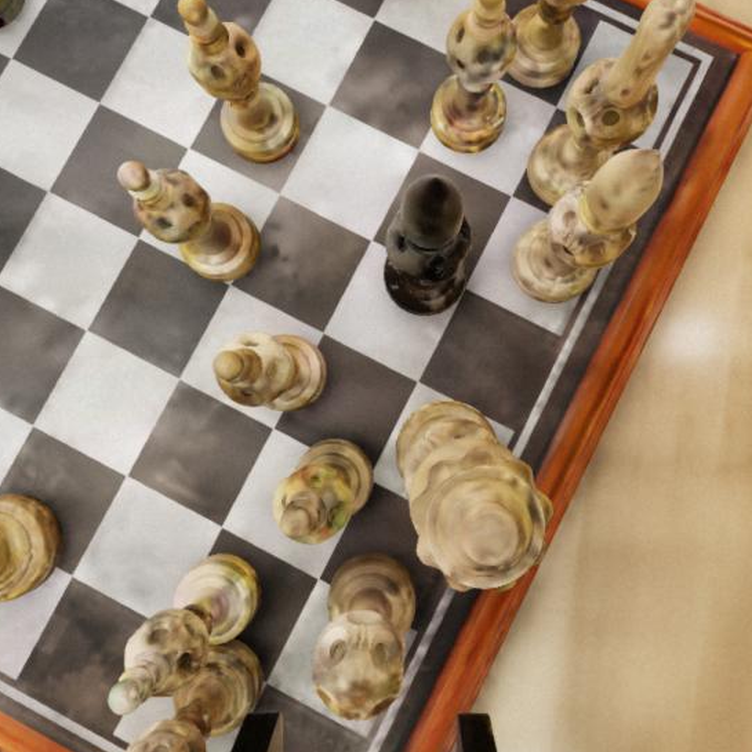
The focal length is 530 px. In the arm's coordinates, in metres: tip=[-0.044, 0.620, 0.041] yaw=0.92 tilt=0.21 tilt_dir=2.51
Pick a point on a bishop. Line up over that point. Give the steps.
Bishop: pixel (596, 240)
Going straight down, the gripper lands at: (376, 695)
Gap right in the picture ≈ 0.059 m
Gap up in the picture ≈ 0.117 m
Picture right, in the arm's axes = (cos(yaw), sin(yaw)) = (cos(0.92), sin(0.92)) = (0.606, 0.796)
Picture up, in the arm's axes = (-sin(yaw), cos(yaw)) = (-0.796, 0.606)
Move = gap right · picture right + gap up · picture up = 0.059 · (0.606, 0.796) + 0.117 · (-0.796, 0.606) = (-0.057, 0.118) m
New position = tip + move = (-0.044, 0.620) + (-0.057, 0.118) = (-0.101, 0.738) m
Distance to move = √((-0.057)² + 0.118²) = 0.131 m
Lined up to begin with (within 0.02 m)? 0.131 ≥ 0.02, so no
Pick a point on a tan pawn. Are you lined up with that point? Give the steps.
Tan pawn: pixel (240, 360)
Going straight down, the gripper lands at: (376, 695)
Gap right in the picture ≈ -0.034 m
Gap up in the picture ≈ 0.083 m
Picture right, in the arm's axes = (cos(yaw), sin(yaw)) = (cos(0.92), sin(0.92)) = (0.606, 0.796)
Picture up, in the arm's axes = (-sin(yaw), cos(yaw)) = (-0.796, 0.606)
Move = gap right · picture right + gap up · picture up = -0.034 · (0.606, 0.796) + 0.083 · (-0.796, 0.606) = (-0.087, 0.023) m
New position = tip + move = (-0.044, 0.620) + (-0.087, 0.023) = (-0.131, 0.643) m
Distance to move = √((-0.087)² + 0.023²) = 0.090 m
Lined up (within 0.02 m)? 0.090 ≥ 0.02, so no
